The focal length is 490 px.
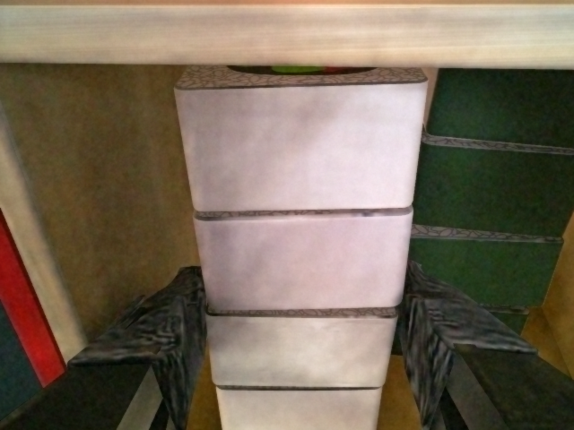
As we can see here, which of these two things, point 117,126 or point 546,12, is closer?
point 546,12

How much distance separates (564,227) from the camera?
11.2 cm

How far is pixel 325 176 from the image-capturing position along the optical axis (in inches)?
2.99

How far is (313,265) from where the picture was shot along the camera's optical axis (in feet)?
0.281

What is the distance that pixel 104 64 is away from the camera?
0.080 metres

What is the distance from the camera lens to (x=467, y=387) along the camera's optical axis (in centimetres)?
6.8

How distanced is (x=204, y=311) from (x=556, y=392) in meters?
0.060

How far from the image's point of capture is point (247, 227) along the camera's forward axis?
0.266 feet

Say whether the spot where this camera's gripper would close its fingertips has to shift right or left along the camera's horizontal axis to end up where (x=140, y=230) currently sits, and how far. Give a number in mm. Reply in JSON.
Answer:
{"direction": "left", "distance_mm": 33}

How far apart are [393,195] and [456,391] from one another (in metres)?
0.031

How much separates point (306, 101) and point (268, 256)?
28 mm

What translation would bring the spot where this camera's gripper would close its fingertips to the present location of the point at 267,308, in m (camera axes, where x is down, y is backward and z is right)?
(0.005, 0.011, -0.007)

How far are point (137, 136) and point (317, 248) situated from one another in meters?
0.042

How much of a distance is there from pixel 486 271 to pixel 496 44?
3.36 inches

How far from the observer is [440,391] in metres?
0.078

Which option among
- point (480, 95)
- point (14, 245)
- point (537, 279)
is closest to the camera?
point (14, 245)

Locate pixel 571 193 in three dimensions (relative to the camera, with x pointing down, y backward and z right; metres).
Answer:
(-0.005, -0.107, 0.063)

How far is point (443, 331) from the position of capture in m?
0.076

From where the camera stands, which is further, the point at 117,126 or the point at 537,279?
the point at 537,279

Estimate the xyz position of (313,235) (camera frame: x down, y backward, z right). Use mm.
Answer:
(3, -82, 4)

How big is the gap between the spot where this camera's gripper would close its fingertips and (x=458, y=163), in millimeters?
42

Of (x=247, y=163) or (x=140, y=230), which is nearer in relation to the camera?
(x=247, y=163)

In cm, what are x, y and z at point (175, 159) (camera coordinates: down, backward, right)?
(-1.3, -11.6, -2.7)

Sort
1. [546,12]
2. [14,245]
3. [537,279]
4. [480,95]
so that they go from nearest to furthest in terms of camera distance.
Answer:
[546,12] → [14,245] → [480,95] → [537,279]

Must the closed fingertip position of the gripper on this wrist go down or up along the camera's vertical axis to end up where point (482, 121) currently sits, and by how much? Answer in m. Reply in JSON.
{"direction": "up", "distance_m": 0.032}

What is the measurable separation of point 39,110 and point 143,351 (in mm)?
37

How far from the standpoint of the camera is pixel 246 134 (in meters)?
0.072
